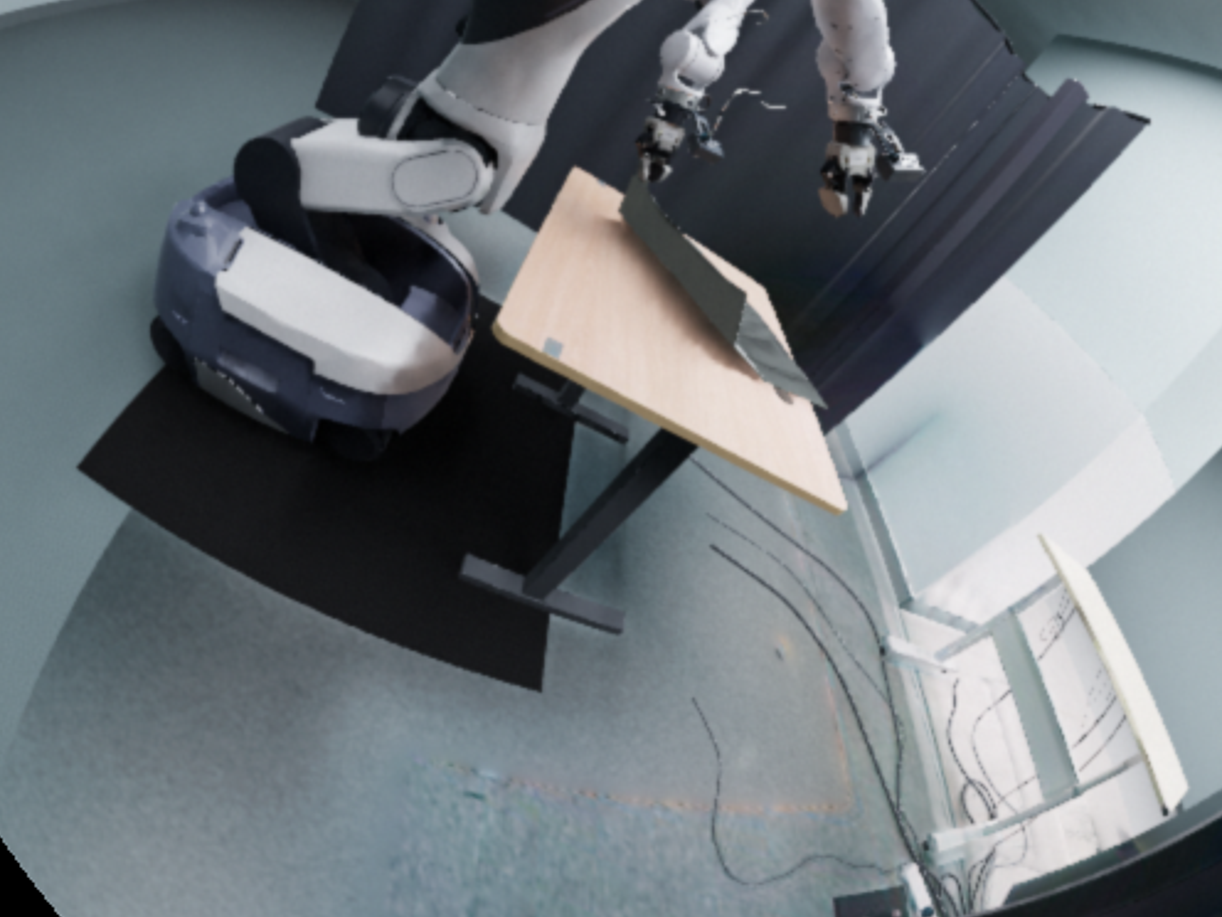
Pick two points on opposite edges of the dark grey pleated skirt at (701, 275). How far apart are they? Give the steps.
True size ≈ 53.6 cm
Edges: (628, 188), (808, 401)
Apparent size = √((808 − 628)² + (401 − 188)²) = 279 px
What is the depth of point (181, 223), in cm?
66.5
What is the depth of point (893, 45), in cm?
162.0
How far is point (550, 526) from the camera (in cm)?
124.5
